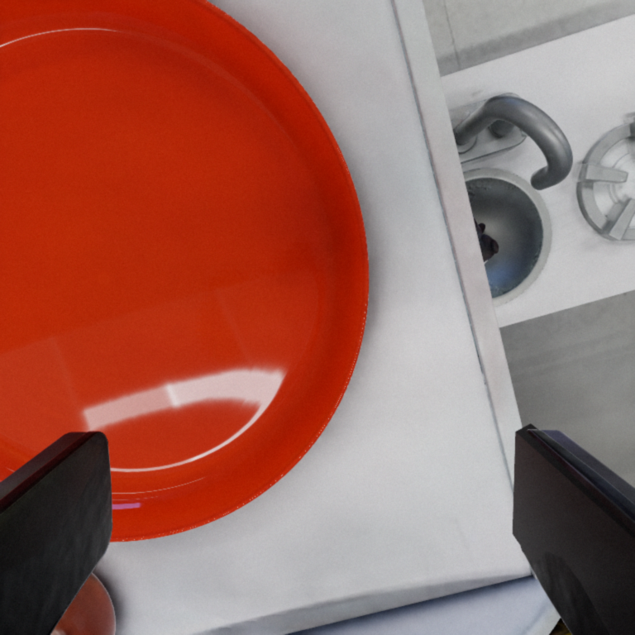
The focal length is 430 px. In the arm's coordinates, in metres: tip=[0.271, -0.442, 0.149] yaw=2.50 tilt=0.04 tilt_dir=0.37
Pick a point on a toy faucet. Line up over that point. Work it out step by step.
Toy faucet: pixel (521, 111)
Spot straight below the gripper: (319, 361)
Error right in the picture ≈ 0.158 m
Error up in the picture ≈ 0.144 m
Picture right, in the arm's axes = (cos(yaw), sin(yaw)) = (cos(2.50), sin(2.50)) = (-0.801, 0.598)
Picture up, in the arm's axes = (-sin(yaw), cos(yaw)) = (-0.598, -0.801)
Move = error right · picture right + error up · picture up = 0.158 · (-0.801, 0.598) + 0.144 · (-0.598, -0.801) = (-0.213, -0.021) m
Goal = tip + move = (0.271, -0.442) + (-0.213, -0.021) = (0.058, -0.463) m
Distance to move = √((-0.213)² + (-0.021)²) = 0.214 m
Lined up to begin with (within 0.02 m)? 0.214 ≥ 0.02, so no
